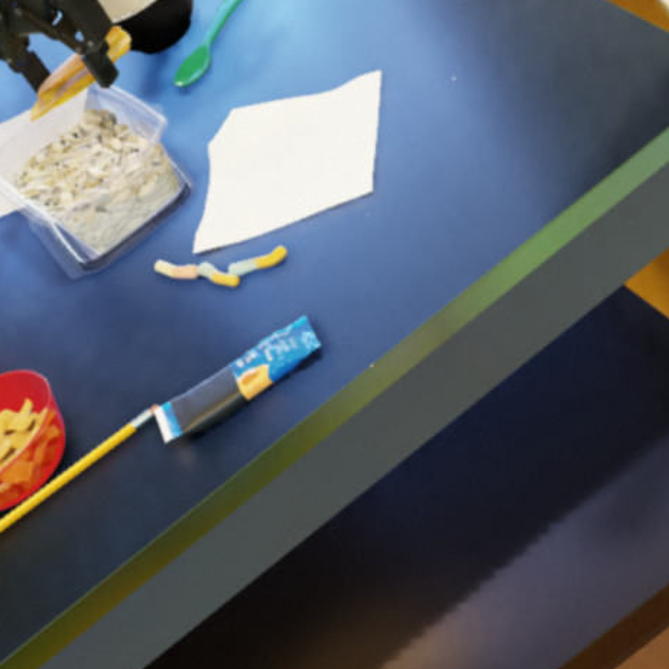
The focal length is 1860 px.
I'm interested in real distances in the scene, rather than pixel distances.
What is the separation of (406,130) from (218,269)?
0.624 ft

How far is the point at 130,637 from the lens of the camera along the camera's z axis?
4.493ft

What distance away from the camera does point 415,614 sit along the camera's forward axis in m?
1.545

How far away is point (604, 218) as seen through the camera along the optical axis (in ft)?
4.545

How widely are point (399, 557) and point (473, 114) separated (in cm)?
39.0

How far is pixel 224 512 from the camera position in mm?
1321

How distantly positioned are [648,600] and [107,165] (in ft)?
1.949

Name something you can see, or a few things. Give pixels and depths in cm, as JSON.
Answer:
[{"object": "snack bar", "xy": [200, 399], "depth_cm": 136.8}, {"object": "white napkin", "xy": [322, 132], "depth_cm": 156.7}, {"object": "green plastic spoon", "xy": [201, 57], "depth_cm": 175.9}]

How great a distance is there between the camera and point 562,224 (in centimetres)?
134.1

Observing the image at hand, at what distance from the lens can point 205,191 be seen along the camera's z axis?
159.8cm

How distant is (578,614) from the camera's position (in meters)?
1.459

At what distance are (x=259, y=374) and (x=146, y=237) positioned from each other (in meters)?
0.283

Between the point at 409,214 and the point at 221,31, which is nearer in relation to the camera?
the point at 409,214

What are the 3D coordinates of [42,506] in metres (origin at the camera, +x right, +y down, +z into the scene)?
(-0.219, 0.129, 1.398)

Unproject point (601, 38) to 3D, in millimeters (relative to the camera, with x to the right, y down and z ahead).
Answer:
(212, -235, 1466)

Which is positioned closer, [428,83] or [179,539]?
[179,539]

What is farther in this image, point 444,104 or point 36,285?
point 36,285

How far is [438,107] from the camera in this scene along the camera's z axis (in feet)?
4.960
